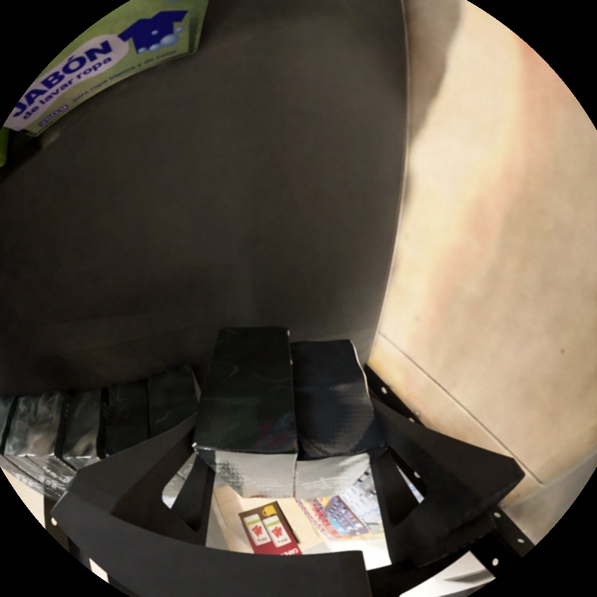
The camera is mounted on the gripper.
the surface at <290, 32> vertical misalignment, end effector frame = up by 0.213 metres
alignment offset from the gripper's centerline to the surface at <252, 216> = left by 0.021 metres, then up by 0.090 metres
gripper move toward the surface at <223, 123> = left by 0.035 metres, then up by 0.143 metres, then forward by 0.040 metres
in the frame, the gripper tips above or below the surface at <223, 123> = below
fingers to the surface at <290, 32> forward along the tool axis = 0.039 metres
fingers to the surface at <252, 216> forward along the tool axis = 0.060 metres
